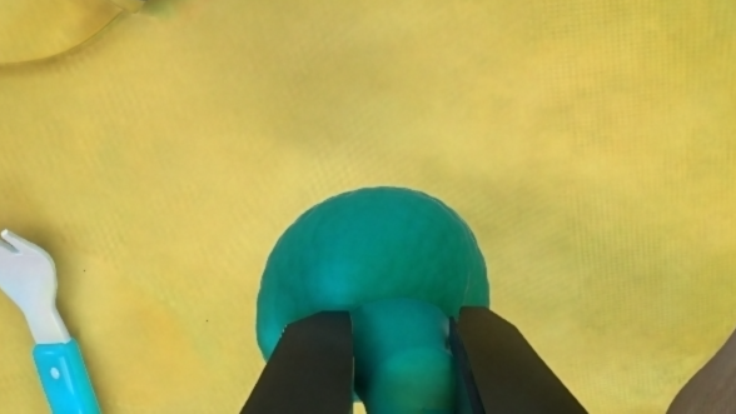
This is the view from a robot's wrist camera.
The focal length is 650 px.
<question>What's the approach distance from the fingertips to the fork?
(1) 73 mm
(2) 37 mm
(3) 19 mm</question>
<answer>(1) 73 mm</answer>
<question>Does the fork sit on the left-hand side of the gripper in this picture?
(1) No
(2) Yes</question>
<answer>(2) Yes</answer>
